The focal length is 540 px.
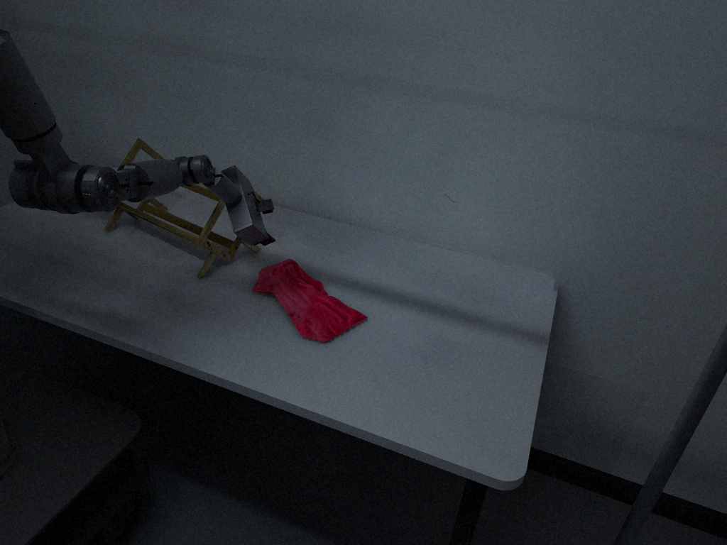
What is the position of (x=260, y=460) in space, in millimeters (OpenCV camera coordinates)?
(-346, 631, 1810)

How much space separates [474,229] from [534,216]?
6.92 inches

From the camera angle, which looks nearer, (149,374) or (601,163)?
(601,163)

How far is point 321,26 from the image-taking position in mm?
1507

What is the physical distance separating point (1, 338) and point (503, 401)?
2119mm

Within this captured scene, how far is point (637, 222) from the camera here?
4.655 ft

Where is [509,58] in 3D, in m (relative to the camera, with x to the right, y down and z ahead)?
(0.368, -0.540, 1.364)

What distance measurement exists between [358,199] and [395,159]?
187 millimetres

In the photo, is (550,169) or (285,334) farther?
(550,169)

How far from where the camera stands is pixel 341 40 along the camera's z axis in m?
1.50

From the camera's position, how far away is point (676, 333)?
1508mm

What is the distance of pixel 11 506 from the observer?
113.3 cm

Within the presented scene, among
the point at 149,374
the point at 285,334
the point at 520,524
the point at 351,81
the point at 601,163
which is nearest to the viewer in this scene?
the point at 285,334

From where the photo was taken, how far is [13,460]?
1.22 meters

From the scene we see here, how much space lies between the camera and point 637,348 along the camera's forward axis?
61.72 inches

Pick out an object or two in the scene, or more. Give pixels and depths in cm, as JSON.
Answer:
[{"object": "wooden rack", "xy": [204, 235], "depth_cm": 133.3}, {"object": "towel", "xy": [318, 315], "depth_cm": 125.9}]

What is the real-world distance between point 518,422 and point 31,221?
4.712ft

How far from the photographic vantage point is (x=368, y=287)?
55.59 inches
